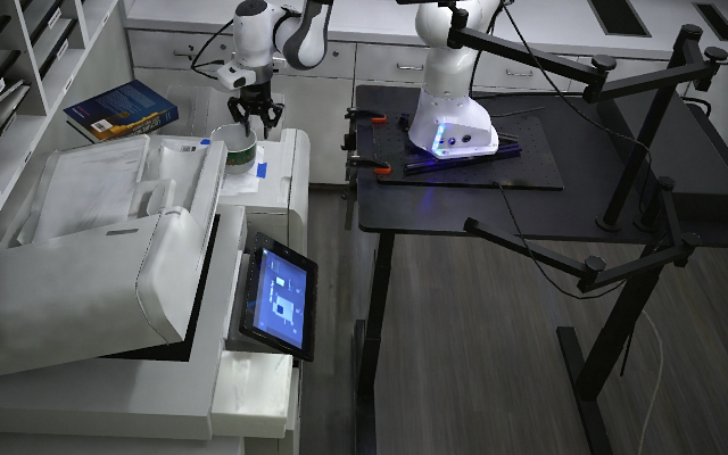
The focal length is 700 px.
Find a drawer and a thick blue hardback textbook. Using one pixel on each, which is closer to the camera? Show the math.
Drawer: at (366, 56), depth ~ 279.8 cm
Thick blue hardback textbook: at (127, 100), depth ~ 195.6 cm
Comparison: 195.6 < 279.8
Answer: thick blue hardback textbook
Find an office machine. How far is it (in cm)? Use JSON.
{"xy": [117, 292], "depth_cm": 113.6}
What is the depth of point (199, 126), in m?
2.046
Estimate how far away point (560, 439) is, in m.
2.450
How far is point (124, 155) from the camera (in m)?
1.470
